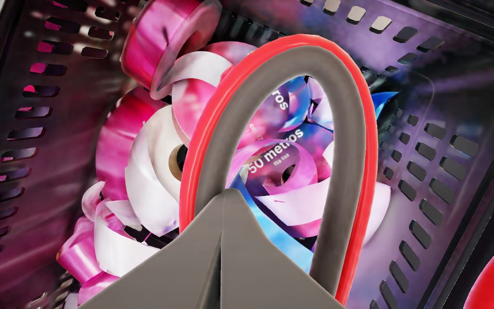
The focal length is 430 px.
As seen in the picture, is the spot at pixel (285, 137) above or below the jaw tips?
above
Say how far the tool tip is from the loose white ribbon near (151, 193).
28.9 cm
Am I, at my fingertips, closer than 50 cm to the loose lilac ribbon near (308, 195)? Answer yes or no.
yes
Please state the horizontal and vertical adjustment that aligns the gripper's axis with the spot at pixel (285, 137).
right 3.9 cm, then down 12.1 cm
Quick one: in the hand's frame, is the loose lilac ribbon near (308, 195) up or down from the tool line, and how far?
down 15.2 cm
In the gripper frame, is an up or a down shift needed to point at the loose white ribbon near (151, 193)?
down
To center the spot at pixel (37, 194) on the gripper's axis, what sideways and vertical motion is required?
left 15.4 cm, then down 12.7 cm
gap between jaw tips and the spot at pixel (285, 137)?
28.7 cm
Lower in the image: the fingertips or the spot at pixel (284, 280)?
the spot at pixel (284, 280)
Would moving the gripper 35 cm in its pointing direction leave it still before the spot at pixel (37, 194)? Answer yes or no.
no
